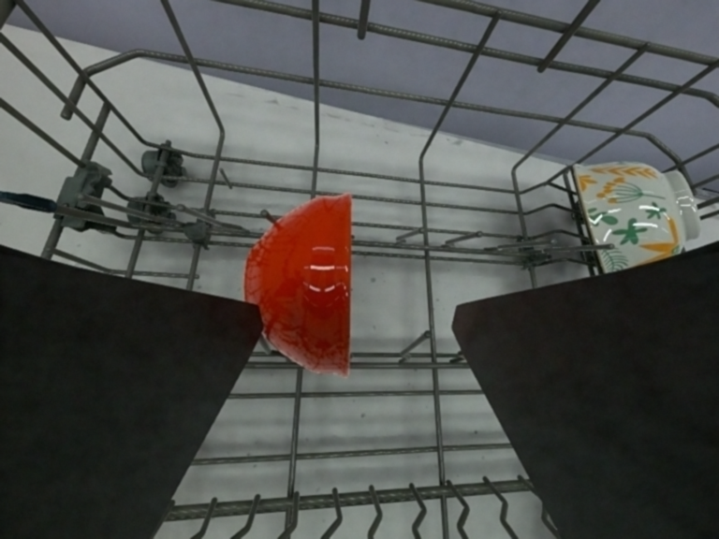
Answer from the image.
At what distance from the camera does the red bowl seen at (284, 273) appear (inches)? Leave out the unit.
4.5
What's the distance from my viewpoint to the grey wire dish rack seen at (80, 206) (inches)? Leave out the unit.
6.2
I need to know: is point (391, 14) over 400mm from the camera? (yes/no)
no
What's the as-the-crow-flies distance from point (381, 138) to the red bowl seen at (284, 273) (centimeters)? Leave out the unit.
26.3
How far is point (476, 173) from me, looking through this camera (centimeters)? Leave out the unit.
32.0
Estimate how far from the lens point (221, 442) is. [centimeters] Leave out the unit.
20.3
